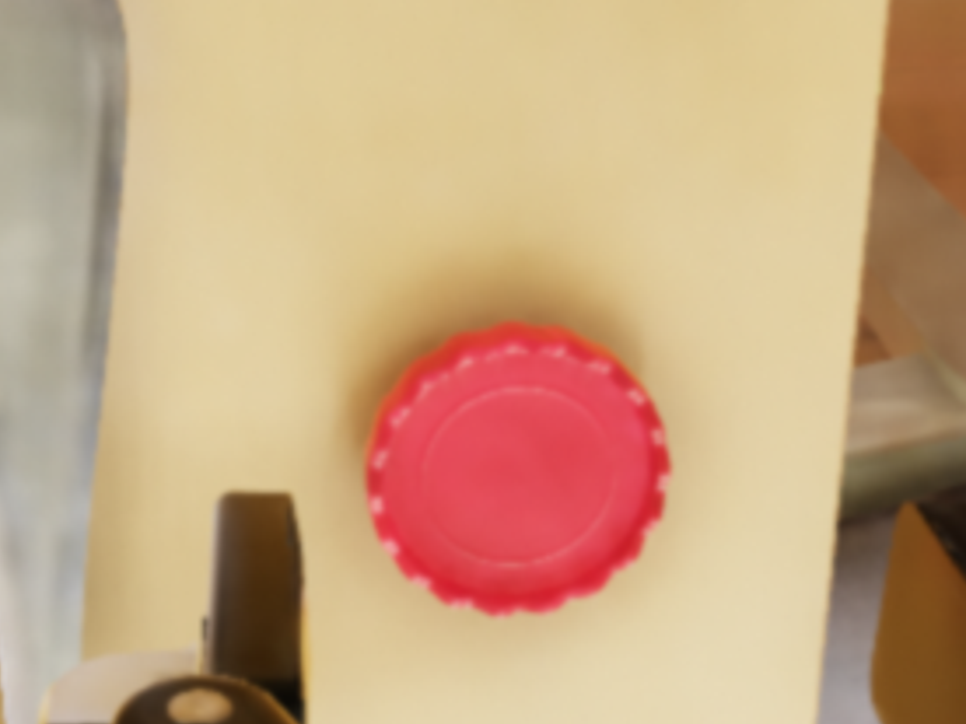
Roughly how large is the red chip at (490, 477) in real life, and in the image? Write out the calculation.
Real size ~ 3.2 cm
Endpoints: (371, 517), (660, 421)
Size in the image = sqrt((660 - 371)**2 + (517 - 421)**2) = 305 px
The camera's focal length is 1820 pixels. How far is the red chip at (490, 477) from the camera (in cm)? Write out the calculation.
Distance = focal length * real size / size in the image = 1820 * 3.2 / 305 = 19.1 cm
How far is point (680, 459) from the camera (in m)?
0.198
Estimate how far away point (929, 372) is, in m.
0.578
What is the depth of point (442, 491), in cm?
19.2
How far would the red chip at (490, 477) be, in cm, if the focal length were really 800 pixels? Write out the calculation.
Distance = focal length * real size / size in the image = 800 * 3.2 / 305 = 8.4 cm
